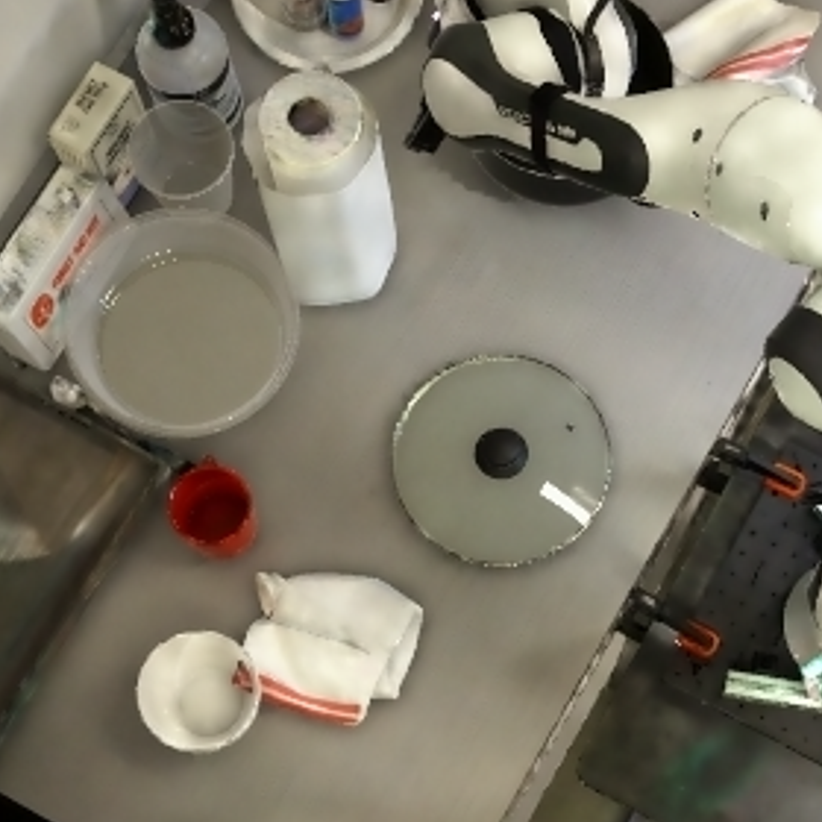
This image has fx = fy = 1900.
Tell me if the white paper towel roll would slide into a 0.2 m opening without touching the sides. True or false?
True
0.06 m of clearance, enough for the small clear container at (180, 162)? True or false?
False
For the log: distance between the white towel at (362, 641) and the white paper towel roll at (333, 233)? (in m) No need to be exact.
Approximately 0.4 m
